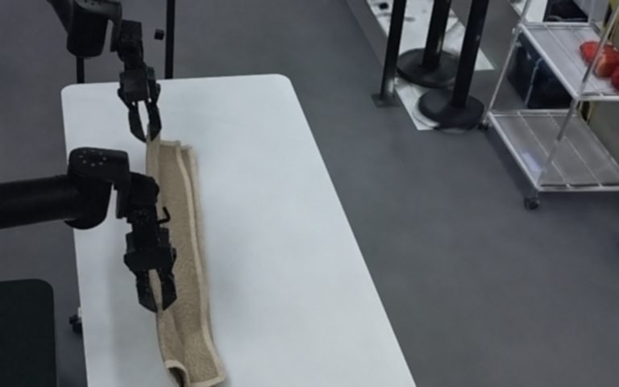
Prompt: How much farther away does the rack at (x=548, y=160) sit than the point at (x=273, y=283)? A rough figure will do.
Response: Close to 1.5 m.

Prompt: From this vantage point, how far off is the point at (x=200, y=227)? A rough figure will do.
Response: Looks like 2.3 m.

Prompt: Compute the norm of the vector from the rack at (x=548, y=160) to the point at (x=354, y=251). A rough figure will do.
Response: Somewhere around 1.6 m.

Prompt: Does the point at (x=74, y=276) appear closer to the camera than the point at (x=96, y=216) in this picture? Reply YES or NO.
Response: NO

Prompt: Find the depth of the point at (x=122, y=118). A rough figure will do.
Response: It's 2.6 m away.

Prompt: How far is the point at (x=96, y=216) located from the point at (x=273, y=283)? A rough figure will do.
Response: That's roughly 0.5 m.

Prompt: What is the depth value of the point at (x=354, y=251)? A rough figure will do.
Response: The camera is 2.3 m from the point at (x=354, y=251).

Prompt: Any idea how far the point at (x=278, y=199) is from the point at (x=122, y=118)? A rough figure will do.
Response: About 0.5 m apart.

